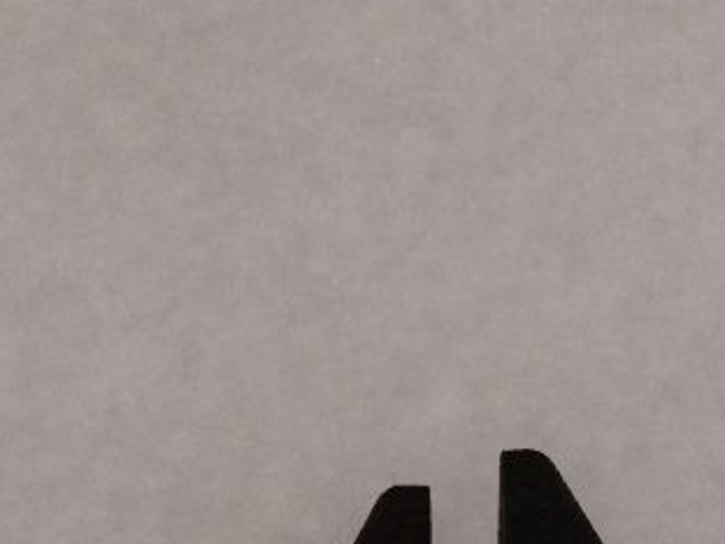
What's the range from the camera to the spot at [187, 103], in inches? Round it. 6 inches
9 inches: is the spot at [628, 156] farther than that from the camera? Return a boolean. false
Compute the depth of the spot at [682, 52] in camera coordinates. Answer in inches. Round it. 6 inches
Please report the distance between the lens and the spot at [59, 275]. Answer in inches. Round it. 6 inches
Taking depth into account, what's the distance between the spot at [591, 426] and the spot at [628, 156], in inches? Round it. 1 inch
The spot at [533, 98] is how far from the camera, in inches? Round it. 6 inches
Tell me how far into the scene the spot at [663, 326] sits, measured from the camera. Answer in inches. Round it. 6 inches
